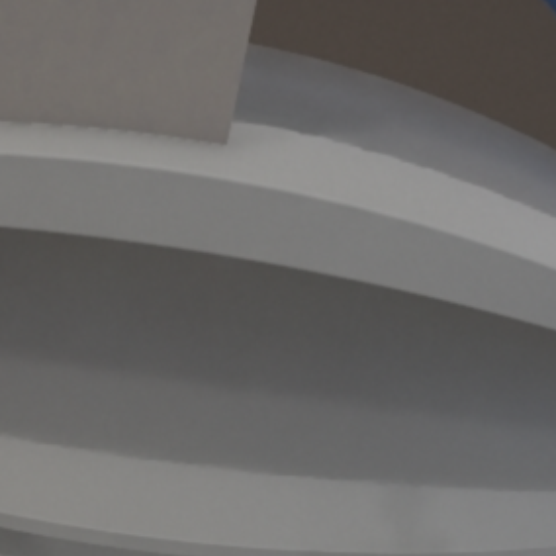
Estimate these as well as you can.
Estimate the camera's range to the surface at [96, 116]. Measure in cm. 21.5
What is the depth value of the surface at [120, 16]? Measure in cm. 18.9
Determine whether the surface at [59, 16] is located at a distance greater than 8cm from the camera. Yes or no? yes
